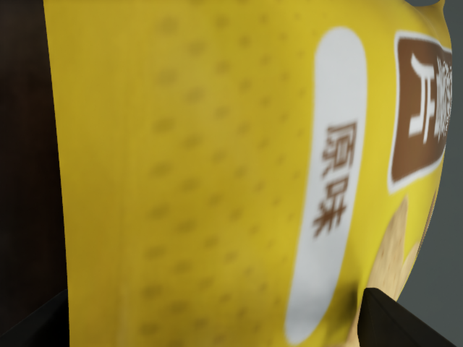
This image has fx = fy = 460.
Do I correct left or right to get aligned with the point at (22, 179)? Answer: The side of the gripper that the point at (22, 179) is on is the left.
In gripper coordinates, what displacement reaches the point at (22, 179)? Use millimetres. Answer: In the end effector's own frame, reaching the point at (22, 179) takes a move of 43 mm to the left, 30 mm up and 8 mm forward.
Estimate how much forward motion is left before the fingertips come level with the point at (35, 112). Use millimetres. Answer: Projected onto the approach axis, the distance from the fingertips to the point at (35, 112) comes to 13 mm.
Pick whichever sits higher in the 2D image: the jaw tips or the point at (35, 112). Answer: In the 2D image, the point at (35, 112) appears higher than the jaw tips.
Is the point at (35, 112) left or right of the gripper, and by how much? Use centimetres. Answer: Lining my fingers up with the point at (35, 112) takes a sideways move of 3.9 cm to the left.
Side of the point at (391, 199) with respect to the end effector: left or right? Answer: The point at (391, 199) is positioned to the gripper's right.
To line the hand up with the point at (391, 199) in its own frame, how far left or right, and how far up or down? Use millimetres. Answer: Aligning the claw with the point at (391, 199) in the gripper's own frame takes 41 mm to the right and 21 mm up.
